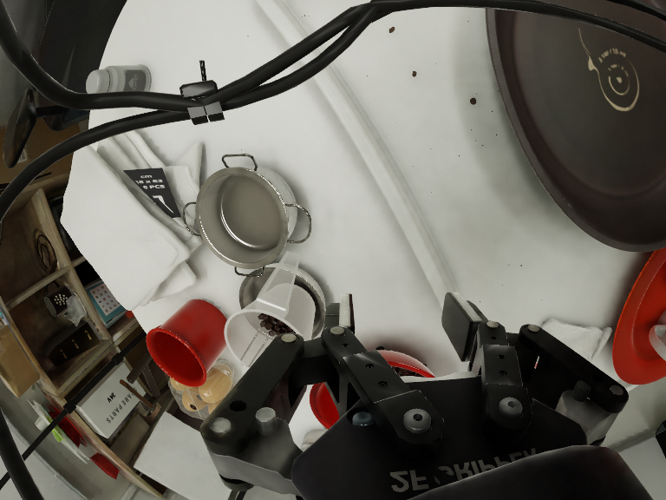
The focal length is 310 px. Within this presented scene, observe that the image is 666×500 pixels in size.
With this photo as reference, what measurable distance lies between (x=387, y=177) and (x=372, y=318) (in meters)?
0.160

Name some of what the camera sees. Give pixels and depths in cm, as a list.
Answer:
- metal container (232, 202): 29.5 cm
- translucent measuring jug (290, 312): 27.0 cm
- red mug (191, 345): 30.4 cm
- folded cloth (114, 225): 26.7 cm

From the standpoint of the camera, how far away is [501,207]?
24.6 centimetres

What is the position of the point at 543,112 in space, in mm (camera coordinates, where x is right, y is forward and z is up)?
(179, 200, 117)

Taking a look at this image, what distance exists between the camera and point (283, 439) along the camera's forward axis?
72mm

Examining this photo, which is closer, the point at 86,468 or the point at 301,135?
the point at 301,135

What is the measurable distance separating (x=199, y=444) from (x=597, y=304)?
135.3cm

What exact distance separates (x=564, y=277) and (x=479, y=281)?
3.83 inches

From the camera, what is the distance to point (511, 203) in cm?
24.3

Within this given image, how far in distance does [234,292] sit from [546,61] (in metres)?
0.406

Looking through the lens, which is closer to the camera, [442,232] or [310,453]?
[310,453]

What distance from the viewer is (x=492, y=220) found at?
0.253 m

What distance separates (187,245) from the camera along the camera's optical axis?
29.9cm

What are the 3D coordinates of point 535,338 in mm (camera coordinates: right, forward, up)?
(83, 103, -36)

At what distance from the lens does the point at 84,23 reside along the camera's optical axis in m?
0.446

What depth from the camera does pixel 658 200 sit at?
0.182 meters

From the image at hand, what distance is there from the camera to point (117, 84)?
228 mm

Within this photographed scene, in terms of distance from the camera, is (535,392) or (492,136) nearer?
(535,392)
